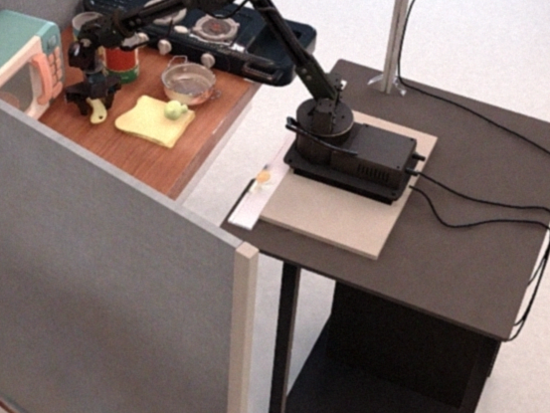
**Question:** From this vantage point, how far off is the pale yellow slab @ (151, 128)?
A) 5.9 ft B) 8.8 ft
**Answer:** A

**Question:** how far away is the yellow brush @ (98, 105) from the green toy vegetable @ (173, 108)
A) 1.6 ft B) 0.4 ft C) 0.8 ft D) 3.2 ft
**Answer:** B

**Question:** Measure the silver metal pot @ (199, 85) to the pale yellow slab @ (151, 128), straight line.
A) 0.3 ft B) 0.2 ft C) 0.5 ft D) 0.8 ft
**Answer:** C

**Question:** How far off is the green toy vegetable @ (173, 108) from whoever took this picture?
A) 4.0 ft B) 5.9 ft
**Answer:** B

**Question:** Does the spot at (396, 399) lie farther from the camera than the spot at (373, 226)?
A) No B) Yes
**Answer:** B

